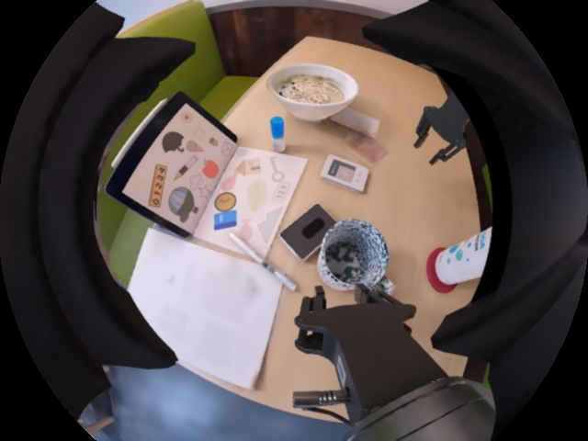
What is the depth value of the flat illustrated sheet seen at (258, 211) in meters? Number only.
0.360
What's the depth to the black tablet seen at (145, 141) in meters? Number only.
0.274
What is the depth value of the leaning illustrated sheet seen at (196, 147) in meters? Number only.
0.350
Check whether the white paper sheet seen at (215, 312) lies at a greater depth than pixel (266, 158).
no
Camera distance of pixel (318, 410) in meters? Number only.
0.079
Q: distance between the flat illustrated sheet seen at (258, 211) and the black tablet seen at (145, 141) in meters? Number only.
0.248
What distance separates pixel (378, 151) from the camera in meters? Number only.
0.420
